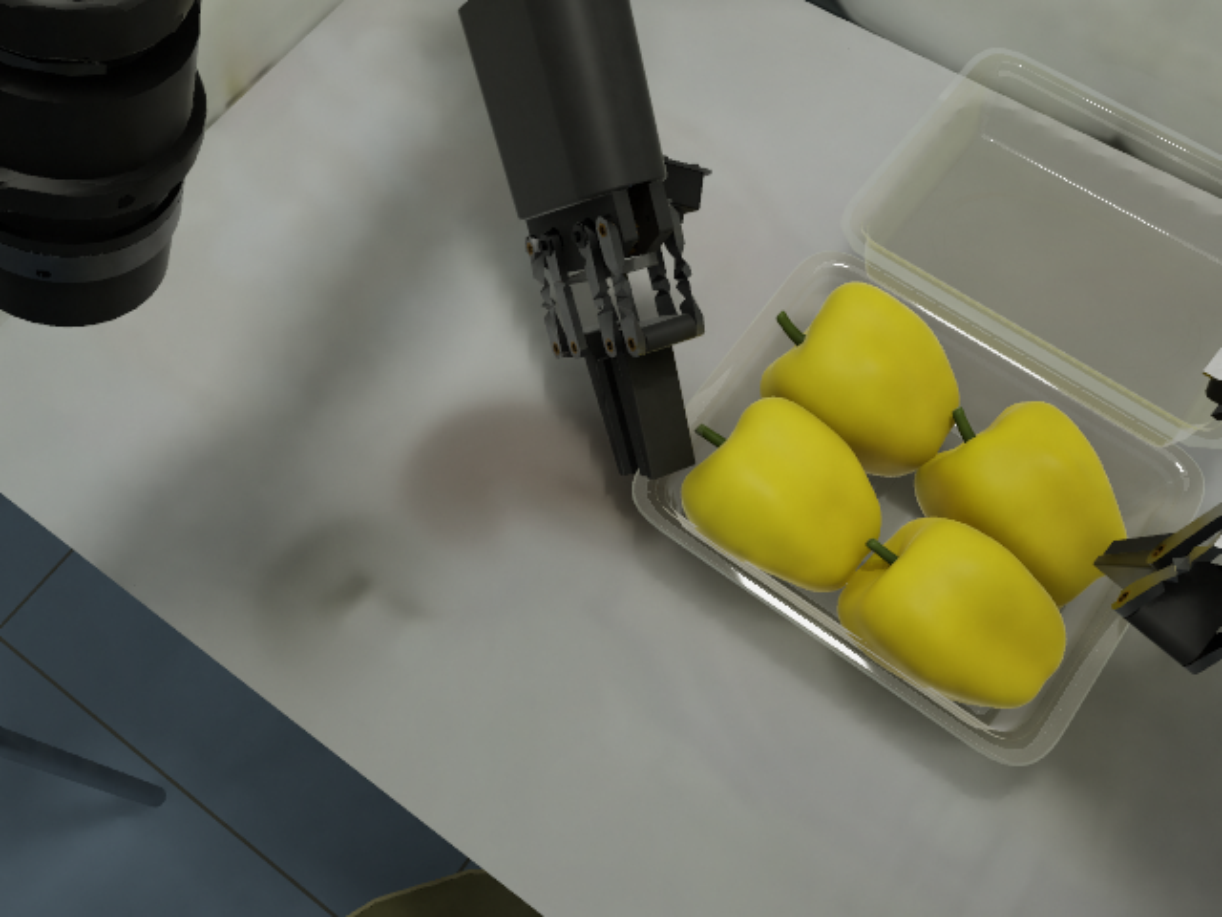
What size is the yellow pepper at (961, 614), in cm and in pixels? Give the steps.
Real span ≈ 8.8 cm
Opposite edges: (872, 554), (1051, 674)
Span in the image = √((1051 - 872)² + (674 - 554)²) = 216 px
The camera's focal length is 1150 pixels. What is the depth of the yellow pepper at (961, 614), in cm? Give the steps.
Distance = focal length × real span / span in the image = 1150 × 8.8 / 216 = 46.9 cm
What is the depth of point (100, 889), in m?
1.20
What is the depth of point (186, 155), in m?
0.32
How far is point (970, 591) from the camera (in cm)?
45.8
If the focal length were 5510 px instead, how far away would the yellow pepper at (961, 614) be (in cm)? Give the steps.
Distance = focal length × real span / span in the image = 5510 × 8.8 / 216 = 224.5 cm
